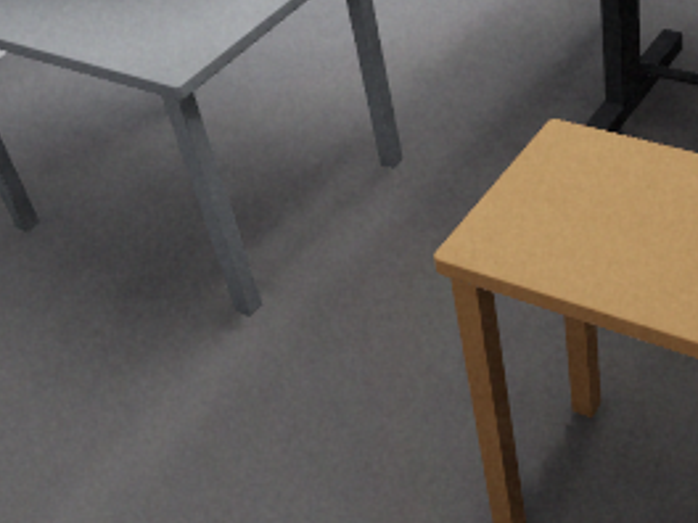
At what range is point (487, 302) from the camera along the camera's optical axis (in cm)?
113.3

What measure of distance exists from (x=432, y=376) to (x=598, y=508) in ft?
1.04

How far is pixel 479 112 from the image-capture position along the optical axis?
2048 mm

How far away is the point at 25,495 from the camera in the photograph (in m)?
1.58

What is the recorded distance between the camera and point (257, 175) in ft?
6.64

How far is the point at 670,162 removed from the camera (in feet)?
3.75

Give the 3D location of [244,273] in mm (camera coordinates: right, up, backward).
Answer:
(-149, -16, -1716)

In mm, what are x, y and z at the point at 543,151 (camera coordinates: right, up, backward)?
(205, 116, -1194)

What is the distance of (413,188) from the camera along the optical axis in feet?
6.29

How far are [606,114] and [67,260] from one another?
0.93 m

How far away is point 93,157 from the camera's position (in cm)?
215.7

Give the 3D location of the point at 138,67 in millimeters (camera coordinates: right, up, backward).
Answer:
(-269, 253, -1529)

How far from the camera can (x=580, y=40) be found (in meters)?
2.17

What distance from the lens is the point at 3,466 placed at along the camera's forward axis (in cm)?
162.9
